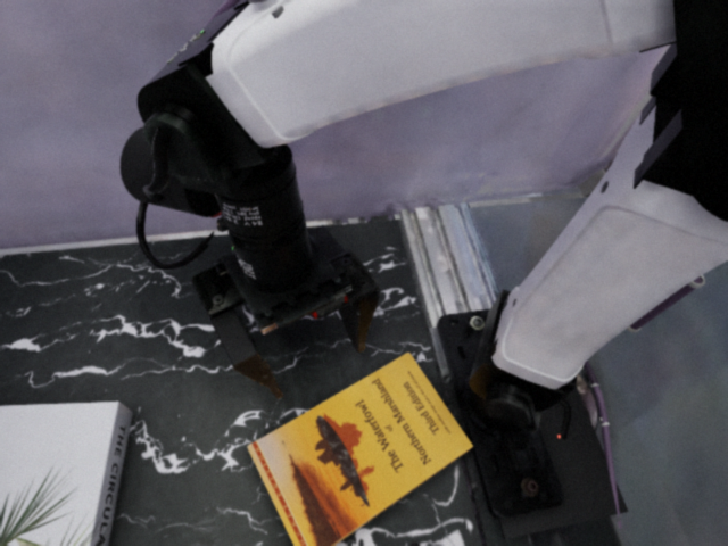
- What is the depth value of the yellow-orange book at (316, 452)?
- 16.2 inches
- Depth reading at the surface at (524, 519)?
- 16.5 inches
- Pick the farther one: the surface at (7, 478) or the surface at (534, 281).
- the surface at (7, 478)
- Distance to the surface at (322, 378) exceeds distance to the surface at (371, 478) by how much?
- 2.4 inches
